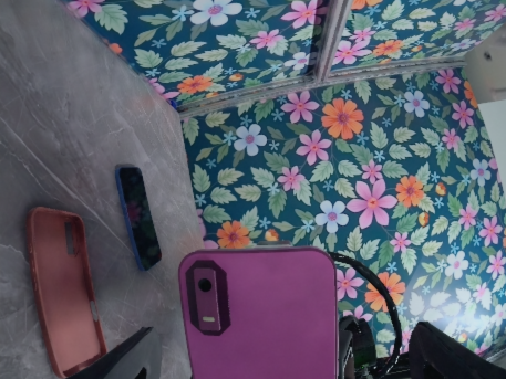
Q1. From the jaws, how far left or right is the phone @ <130, 203> (millimetres)?
A1. 206 mm left

Q2. Looking at the image, is the pink phone case @ <58, 323> situated on the gripper's left or right?
A2. Left

Q3. How much further along its pointing direction must the tool tip go to reach the level of the surface at <92, 120> (millimetres)?
A3. 254 mm

Q4. How far must the fingertips go to be at the surface at <53, 365> (millimetres)?
A4. 211 mm

Q5. Looking at the gripper, is the surface at <76, 286> off to its left or its right?
A5. Left

Q6. what correction lines the end effector up with the surface at <92, 120>? horizontal and vertical
(in millimetres)
A6. 239 mm left and 50 mm up

